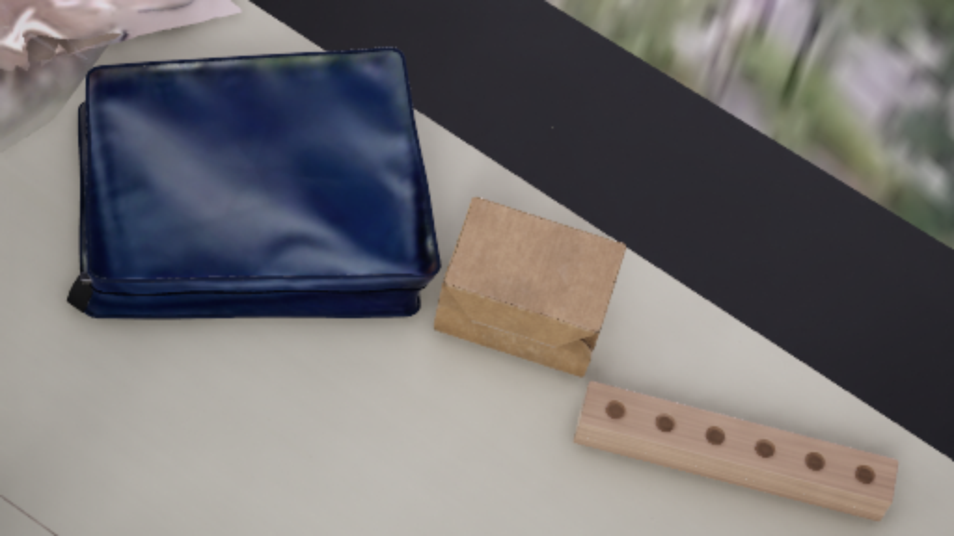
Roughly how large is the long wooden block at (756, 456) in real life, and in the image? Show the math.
Physical size ~ 20.3 cm
Edges: (579, 411), (894, 492)
Apparent size = sqrt((894 - 579)**2 + (492 - 411)**2) = 325 px
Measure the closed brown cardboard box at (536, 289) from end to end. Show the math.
Physical size ~ 10.2 cm
Edges: (450, 262), (607, 312)
Apparent size = sqrt((607 - 450)**2 + (312 - 262)**2) = 165 px
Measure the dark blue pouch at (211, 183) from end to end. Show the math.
Physical size ~ 22.0 cm
Edges: (80, 184), (428, 182)
Apparent size = sqrt((428 - 80)**2 + (184 - 182)**2) = 348 px
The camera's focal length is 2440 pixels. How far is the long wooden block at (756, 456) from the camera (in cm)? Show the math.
Distance = focal length * physical size / apparent size = 2440 * 20.3 / 325 = 152.4 cm
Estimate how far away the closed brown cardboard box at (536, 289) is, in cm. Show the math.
Distance = focal length * physical size / apparent size = 2440 * 10.2 / 165 = 150.8 cm
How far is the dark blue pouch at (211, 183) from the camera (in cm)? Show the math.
Distance = focal length * physical size / apparent size = 2440 * 22.0 / 348 = 154.3 cm
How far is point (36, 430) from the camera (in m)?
1.514
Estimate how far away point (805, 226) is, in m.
2.069
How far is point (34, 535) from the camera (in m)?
1.482
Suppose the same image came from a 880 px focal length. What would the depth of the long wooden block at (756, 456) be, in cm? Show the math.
Distance = focal length * physical size / apparent size = 880 * 20.3 / 325 = 55.0 cm
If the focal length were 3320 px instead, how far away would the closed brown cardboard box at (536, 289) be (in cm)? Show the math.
Distance = focal length * physical size / apparent size = 3320 * 10.2 / 165 = 205.2 cm
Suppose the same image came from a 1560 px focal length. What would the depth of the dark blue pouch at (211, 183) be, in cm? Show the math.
Distance = focal length * physical size / apparent size = 1560 * 22.0 / 348 = 98.6 cm
